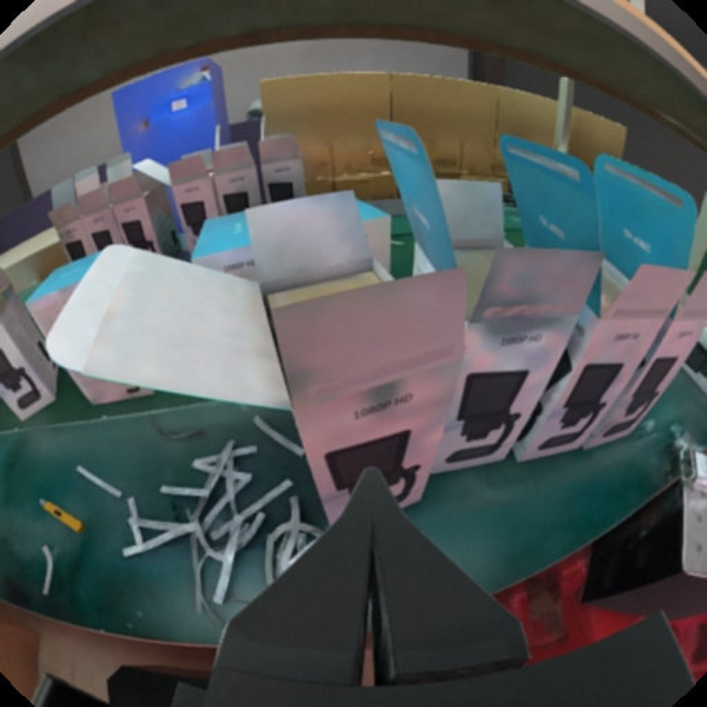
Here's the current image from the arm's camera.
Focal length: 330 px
how far away is the open box at (263, 340) from the camera in this shot
Answer: 8.2 inches
What is the direct line distance between the open box at (263, 340) and the point at (216, 310)?
Answer: 1.5 inches
Depth of the point at (496, 421) from the viewer?
Answer: 12.4 inches
Depth difference? the point at (521, 409) vs. the point at (216, 310).
Answer: 4.0 inches
Range to the point at (503, 298)?
Answer: 8.0 inches
Find the distance between the point at (355, 501) and the camera.
Answer: 3.0 inches
